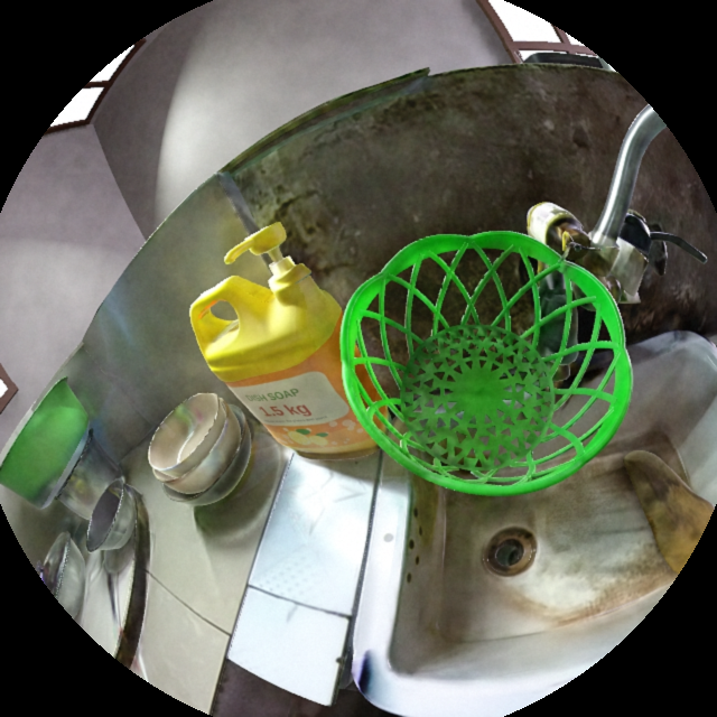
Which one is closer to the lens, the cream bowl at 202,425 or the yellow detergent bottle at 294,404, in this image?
the yellow detergent bottle
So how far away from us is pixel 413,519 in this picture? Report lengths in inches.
about 9.1 inches
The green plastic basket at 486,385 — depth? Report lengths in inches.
about 6.9 inches
